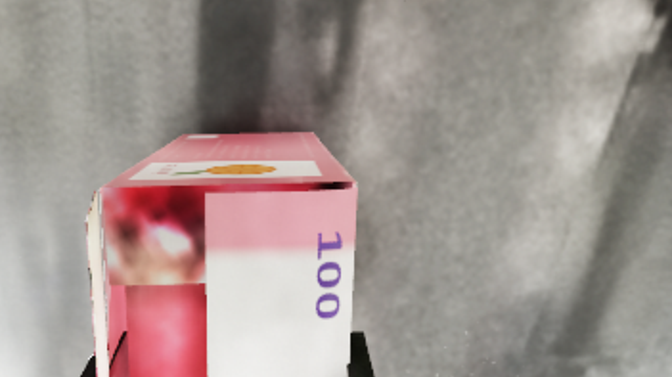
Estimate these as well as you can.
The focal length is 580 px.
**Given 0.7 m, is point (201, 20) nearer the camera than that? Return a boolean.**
true

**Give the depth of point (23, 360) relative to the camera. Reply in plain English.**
Approximately 0.311 m.

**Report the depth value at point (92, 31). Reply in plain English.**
Around 0.288 m.

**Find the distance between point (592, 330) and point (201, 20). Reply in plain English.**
Just about 0.267 m.

